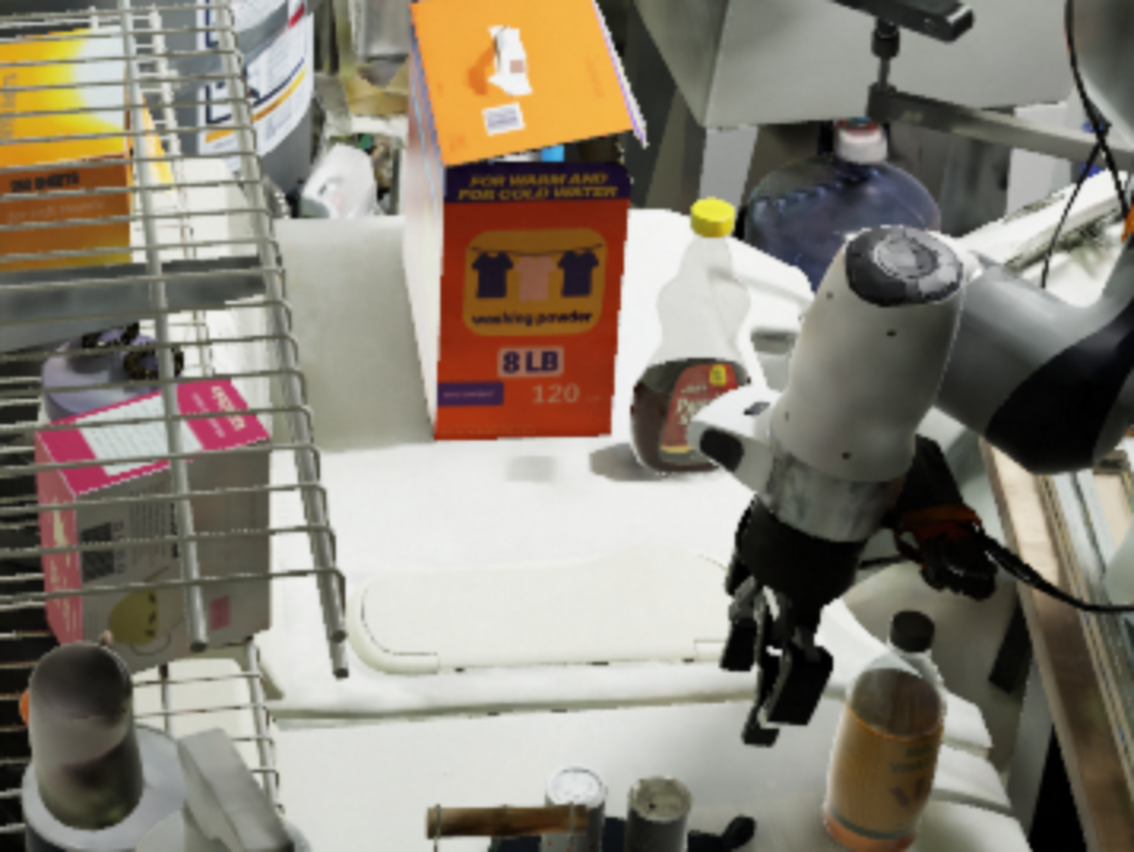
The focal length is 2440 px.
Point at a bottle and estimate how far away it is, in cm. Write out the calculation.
Pixel: (904, 749)
Endpoints: (836, 735), (937, 760)
Size in the image = √((937 - 836)² + (760 - 735)²) = 104 px
Actual size ≈ 6.9 cm
Distance from the camera = focal length × actual size / size in the image = 2440 × 6.9 / 104 = 161.9 cm
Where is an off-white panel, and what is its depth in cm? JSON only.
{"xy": [571, 603], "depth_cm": 189.8}
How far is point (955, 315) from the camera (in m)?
1.391
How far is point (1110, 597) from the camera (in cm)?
198.0
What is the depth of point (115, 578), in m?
1.358
